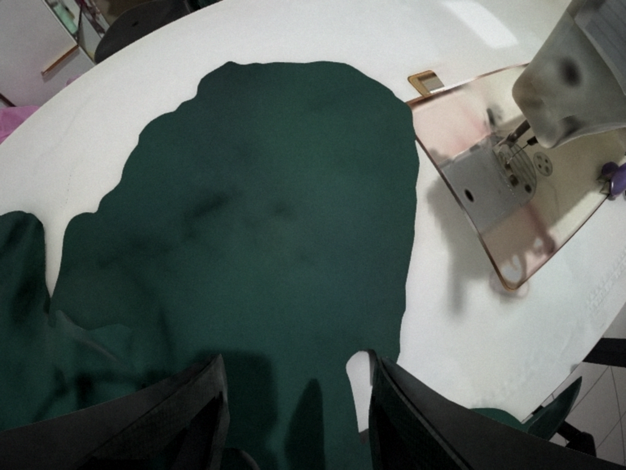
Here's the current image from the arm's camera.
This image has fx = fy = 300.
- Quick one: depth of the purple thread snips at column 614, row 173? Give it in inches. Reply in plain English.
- I'd estimate 8.7 in.
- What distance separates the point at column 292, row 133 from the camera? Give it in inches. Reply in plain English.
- The depth is 8.7 in.
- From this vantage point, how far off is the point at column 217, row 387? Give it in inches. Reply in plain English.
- The depth is 2.9 in.
